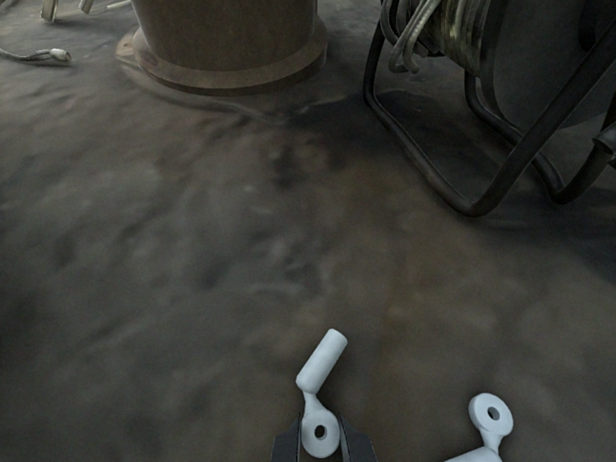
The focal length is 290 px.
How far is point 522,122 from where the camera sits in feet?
0.848

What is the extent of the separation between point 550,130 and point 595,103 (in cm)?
10.3

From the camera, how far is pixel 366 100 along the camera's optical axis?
1.306ft

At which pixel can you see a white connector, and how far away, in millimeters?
[327, 446], 160 millimeters

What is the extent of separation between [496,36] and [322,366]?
243 millimetres

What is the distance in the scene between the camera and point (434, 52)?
324 millimetres

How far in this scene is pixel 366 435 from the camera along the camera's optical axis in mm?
143

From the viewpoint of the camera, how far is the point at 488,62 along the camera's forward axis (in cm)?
20.9

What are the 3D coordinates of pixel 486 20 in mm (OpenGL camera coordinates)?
(120, 142, -197)

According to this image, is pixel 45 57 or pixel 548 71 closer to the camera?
pixel 548 71

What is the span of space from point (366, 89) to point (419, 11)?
141 mm

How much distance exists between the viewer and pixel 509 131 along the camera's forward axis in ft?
1.234

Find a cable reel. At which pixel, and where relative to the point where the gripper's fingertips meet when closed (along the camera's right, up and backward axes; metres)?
[559,58], offset (0.184, 0.243, -0.045)

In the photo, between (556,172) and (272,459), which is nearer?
(272,459)

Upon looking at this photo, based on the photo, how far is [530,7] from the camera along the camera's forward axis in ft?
0.614

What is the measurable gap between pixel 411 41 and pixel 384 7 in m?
0.081

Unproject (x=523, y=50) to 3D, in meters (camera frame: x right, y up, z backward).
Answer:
(0.154, 0.129, -0.208)

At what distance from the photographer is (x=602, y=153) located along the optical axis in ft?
0.818

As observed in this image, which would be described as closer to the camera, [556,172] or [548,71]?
[548,71]
